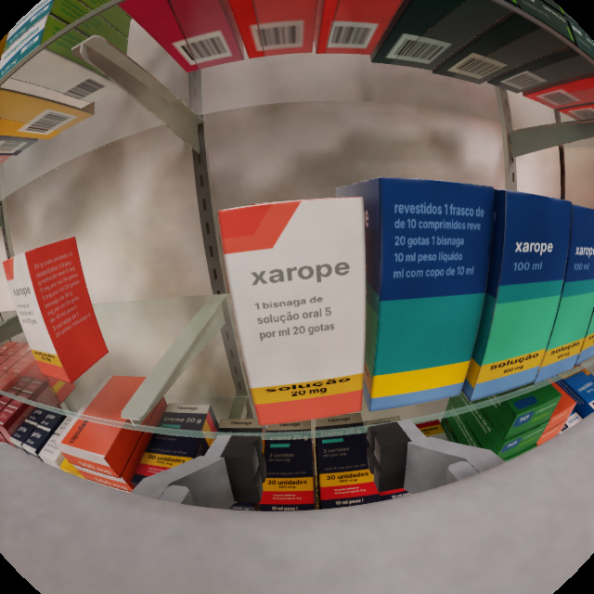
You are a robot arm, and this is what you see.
vertical offset of the blue green box near (519, 300) from the tool axis in the tool frame?
a: up by 0.051 m
b: down by 0.051 m

a: up by 0.051 m

what move, relative to the hand itself, reaches the red white box near (54, 301)
a: left by 0.207 m, up by 0.050 m, forward by 0.070 m
b: right by 0.207 m, up by 0.050 m, forward by 0.070 m
c: right by 0.207 m, down by 0.050 m, forward by 0.070 m
d: left by 0.207 m, down by 0.050 m, forward by 0.070 m

a: left by 0.207 m, up by 0.050 m, forward by 0.070 m

Distance the end effector must still advance to draw even with the blue green box near (519, 300)?
a: 0.031 m
b: 0.049 m
c: 0.077 m

a: 0.031 m

Robot self-check: advance 0.01 m in gripper direction; still short of the spot at pixel (241, 231)?
a: No
b: Yes

b: Yes

Looking down the gripper's axis, how far ahead of the tips is the spot at pixel (566, 229)?

0.016 m.

Operator question: is the blue green box near (519, 300) on the right of the gripper?
a: Yes
b: No

a: Yes

